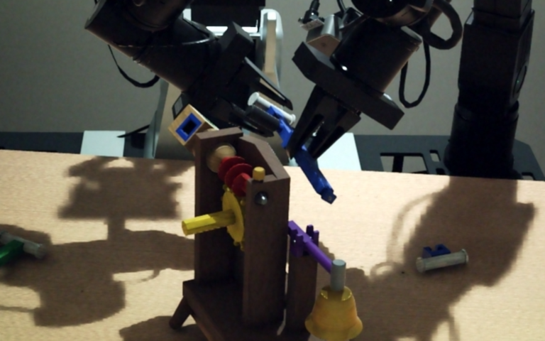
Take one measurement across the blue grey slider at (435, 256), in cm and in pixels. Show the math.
True size ≈ 5.2 cm
Opposite edges: (415, 261), (466, 251)
Size in the image = sqrt((466 - 415)^2 + (261 - 251)^2) = 52 px
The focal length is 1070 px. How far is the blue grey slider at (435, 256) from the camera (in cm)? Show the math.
Depth = focal length * true size / size in the image = 1070 * 5.2 / 52 = 107.0 cm
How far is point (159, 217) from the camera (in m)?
1.111
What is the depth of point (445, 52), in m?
2.385
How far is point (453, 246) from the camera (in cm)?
108.0
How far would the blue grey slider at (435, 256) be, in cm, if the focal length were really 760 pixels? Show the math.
Depth = focal length * true size / size in the image = 760 * 5.2 / 52 = 76.0 cm
